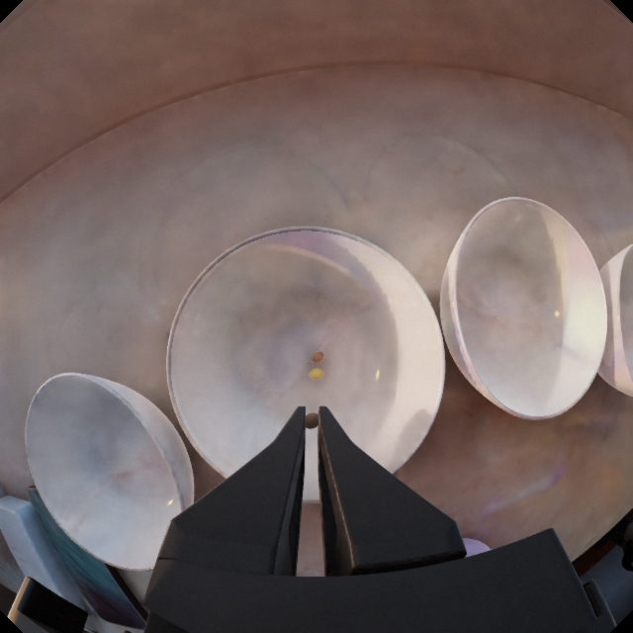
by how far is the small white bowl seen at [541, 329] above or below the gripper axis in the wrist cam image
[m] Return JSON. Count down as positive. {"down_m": -0.009}
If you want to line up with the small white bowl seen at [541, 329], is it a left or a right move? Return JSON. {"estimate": "right"}
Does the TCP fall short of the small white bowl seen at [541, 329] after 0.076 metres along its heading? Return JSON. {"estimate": false}
